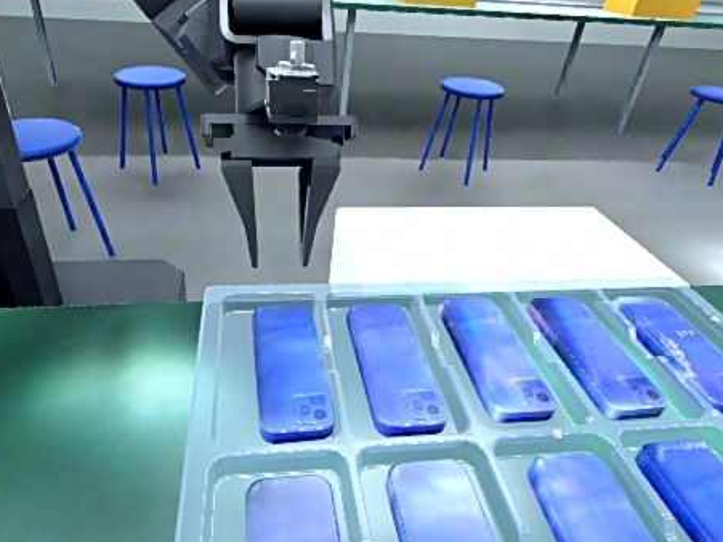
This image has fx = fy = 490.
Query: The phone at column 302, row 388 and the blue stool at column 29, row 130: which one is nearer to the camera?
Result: phone
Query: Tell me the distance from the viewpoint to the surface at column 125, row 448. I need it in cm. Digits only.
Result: 31
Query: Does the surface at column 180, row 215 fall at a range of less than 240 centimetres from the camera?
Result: yes
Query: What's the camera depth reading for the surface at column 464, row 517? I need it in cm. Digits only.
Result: 30
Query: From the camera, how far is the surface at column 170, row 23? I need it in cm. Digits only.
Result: 54
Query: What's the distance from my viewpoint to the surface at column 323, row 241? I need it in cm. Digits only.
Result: 191
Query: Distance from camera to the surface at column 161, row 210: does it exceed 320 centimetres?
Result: no
